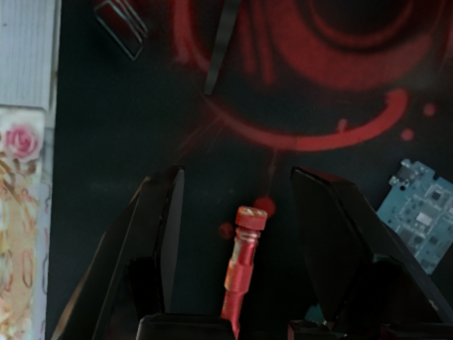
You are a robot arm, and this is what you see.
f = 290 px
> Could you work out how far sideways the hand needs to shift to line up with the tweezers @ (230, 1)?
Left: 0.1 in.
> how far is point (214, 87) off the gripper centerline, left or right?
Left: 0.4 in.
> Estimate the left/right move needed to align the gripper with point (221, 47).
Left: 0.3 in.
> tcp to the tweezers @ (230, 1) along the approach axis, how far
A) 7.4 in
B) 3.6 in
B) 3.6 in
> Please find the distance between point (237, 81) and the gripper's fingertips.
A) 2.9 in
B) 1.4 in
A) 2.9 in
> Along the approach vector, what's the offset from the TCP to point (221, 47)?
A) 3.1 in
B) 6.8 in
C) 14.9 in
A) 3.1 in
